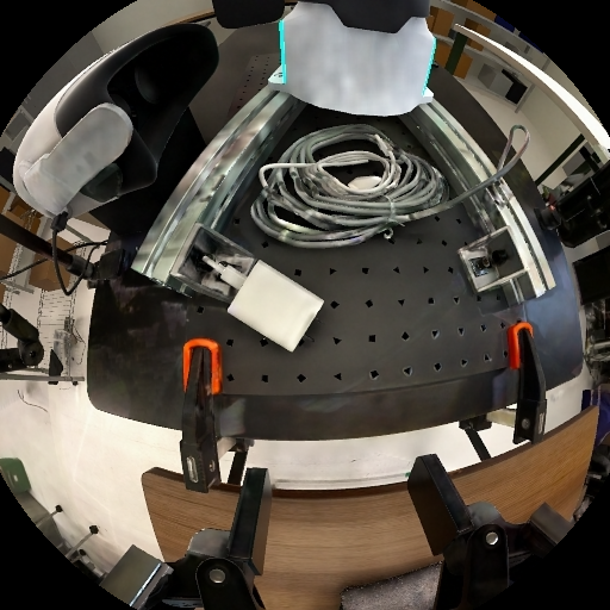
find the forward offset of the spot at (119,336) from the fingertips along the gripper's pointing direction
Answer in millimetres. 108 millimetres.
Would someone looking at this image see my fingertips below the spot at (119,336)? Yes.
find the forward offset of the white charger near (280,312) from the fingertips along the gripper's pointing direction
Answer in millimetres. 75 millimetres.
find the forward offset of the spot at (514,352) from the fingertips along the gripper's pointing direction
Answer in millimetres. 74 millimetres.
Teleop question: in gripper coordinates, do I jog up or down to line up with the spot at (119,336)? Up.
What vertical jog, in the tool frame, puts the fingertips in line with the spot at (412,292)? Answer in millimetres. Up 54 millimetres.
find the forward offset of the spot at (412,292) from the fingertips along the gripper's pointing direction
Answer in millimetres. 106 millimetres.
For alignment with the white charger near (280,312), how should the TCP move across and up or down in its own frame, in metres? Left 0.029 metres, then up 0.046 metres.
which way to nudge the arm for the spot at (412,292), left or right Right.
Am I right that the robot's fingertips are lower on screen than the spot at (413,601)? No.
